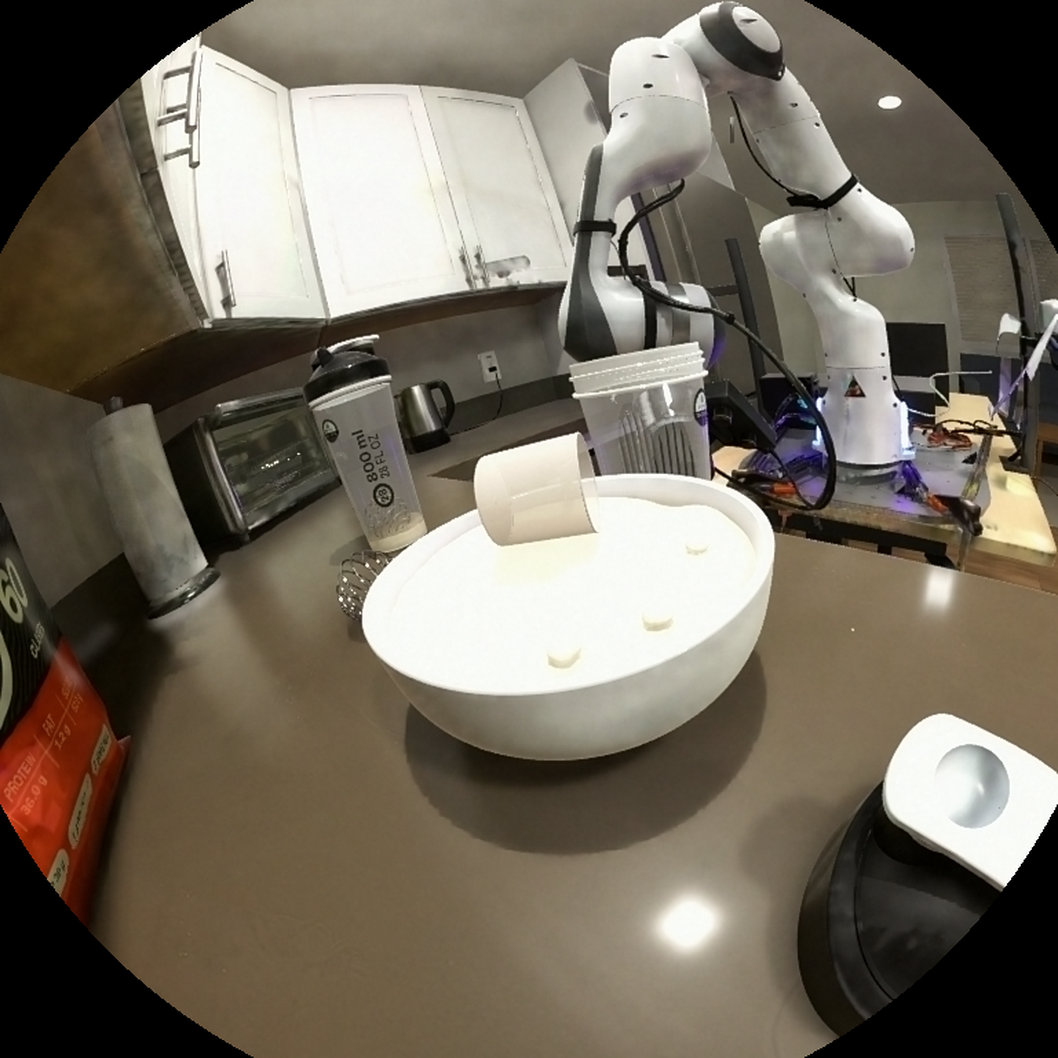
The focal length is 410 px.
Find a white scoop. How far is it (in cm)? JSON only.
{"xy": [551, 481], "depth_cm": 16.5}
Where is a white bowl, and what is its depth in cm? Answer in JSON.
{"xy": [668, 689], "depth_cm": 9.1}
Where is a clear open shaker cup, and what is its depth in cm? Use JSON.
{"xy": [628, 408], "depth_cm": 22.4}
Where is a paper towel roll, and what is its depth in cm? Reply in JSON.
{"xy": [128, 473], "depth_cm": 38.1}
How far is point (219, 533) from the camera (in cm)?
66.8
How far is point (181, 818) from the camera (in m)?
0.12
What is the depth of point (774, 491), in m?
0.55
